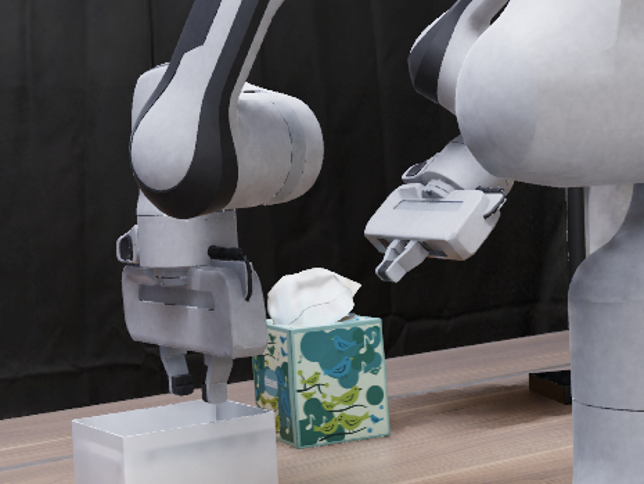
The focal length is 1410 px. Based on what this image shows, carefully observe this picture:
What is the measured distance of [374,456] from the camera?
1451 millimetres

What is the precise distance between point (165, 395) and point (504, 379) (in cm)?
45.2

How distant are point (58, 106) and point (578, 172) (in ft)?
3.493

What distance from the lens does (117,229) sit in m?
1.846

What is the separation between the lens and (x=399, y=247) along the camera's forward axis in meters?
1.575

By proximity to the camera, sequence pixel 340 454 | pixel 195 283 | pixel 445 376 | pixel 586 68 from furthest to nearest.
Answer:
pixel 445 376 → pixel 340 454 → pixel 195 283 → pixel 586 68

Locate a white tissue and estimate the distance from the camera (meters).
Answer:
(319, 284), 1.569 meters

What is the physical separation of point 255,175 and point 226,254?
9.6 cm

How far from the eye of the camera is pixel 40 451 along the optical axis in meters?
1.554

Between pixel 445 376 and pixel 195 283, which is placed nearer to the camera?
pixel 195 283

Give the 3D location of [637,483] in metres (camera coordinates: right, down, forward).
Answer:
(0.192, 0.146, 0.866)

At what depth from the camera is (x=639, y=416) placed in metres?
0.869

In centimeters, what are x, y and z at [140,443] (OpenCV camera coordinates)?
(-15.8, 17.5, 122.4)

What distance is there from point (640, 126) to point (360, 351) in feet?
2.370

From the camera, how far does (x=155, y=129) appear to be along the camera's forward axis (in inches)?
42.92

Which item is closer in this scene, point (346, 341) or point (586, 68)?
point (586, 68)

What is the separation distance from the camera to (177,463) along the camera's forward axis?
1.246m

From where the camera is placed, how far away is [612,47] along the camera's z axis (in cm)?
83.7
